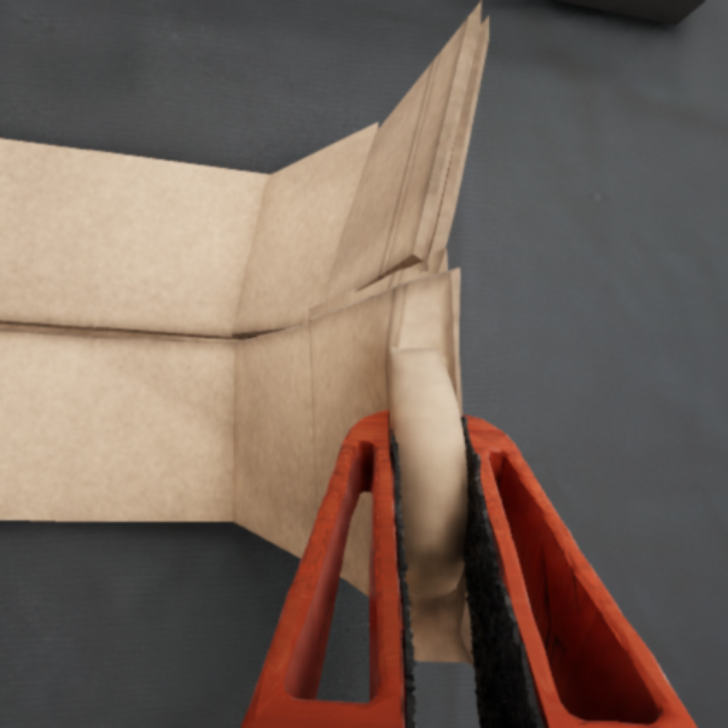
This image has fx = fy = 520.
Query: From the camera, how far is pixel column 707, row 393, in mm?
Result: About 290 mm
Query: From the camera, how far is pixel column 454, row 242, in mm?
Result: About 265 mm
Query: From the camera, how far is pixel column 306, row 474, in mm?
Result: About 168 mm
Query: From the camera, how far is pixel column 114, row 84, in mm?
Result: About 236 mm
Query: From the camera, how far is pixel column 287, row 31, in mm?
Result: About 253 mm
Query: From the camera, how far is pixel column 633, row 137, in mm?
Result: About 288 mm
